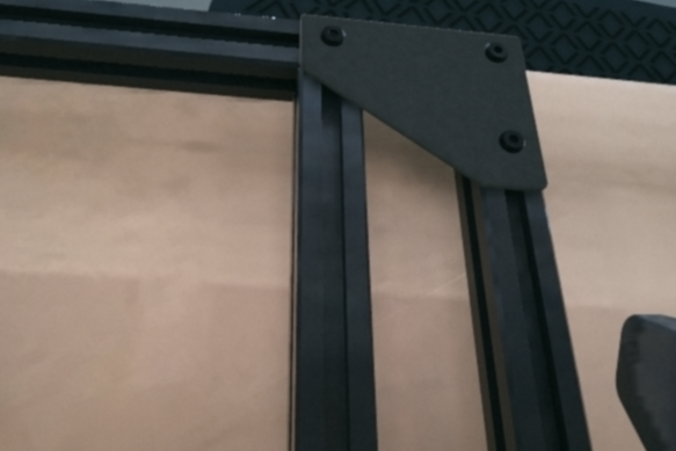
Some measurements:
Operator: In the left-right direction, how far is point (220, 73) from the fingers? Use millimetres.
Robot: 27 to the left
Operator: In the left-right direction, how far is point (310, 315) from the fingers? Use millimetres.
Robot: 2 to the right
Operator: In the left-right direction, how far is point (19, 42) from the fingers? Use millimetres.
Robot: 85 to the left
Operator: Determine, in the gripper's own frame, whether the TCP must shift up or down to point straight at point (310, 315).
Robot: down
